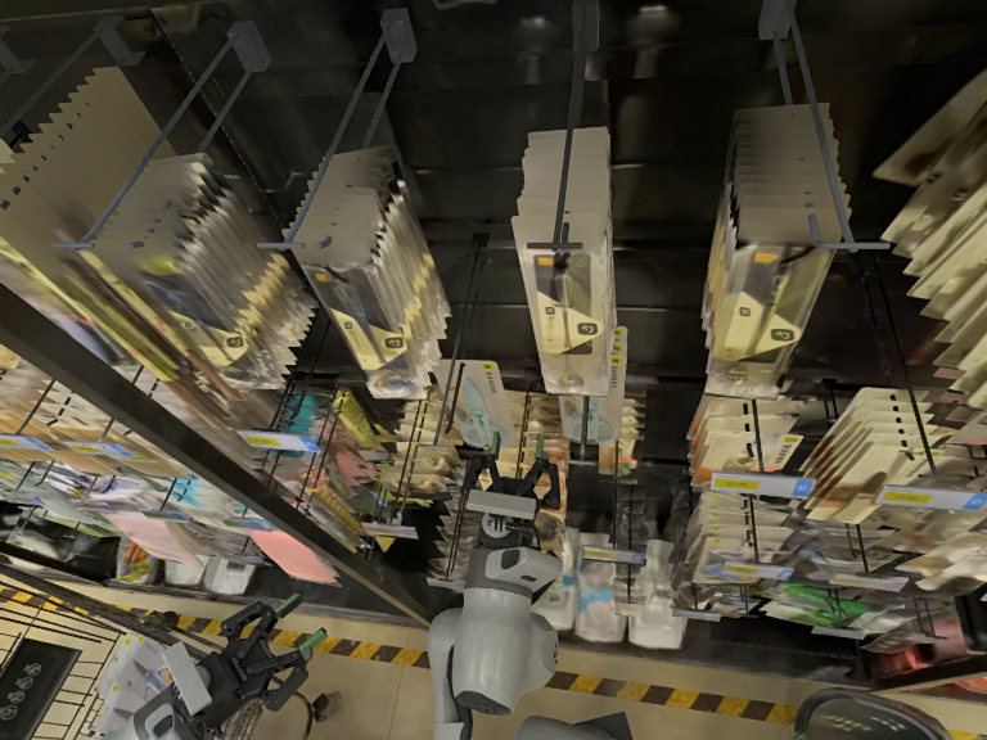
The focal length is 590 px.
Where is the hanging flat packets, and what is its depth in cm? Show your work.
Location: (190, 292)
Edge pixels: (168, 325), (262, 228)
Apparent size = sqrt((262 - 168)^2 + (325 - 228)^2) = 135 px
Real size ≈ 14.3 cm
Distance = focal length * real size / apparent size = 590 * 14.3 / 135 = 62.5 cm
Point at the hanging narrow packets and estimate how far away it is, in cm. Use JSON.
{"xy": [399, 307], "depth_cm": 57.9}
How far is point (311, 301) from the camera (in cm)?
75.7
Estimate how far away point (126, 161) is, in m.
0.682
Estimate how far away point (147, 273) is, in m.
0.557
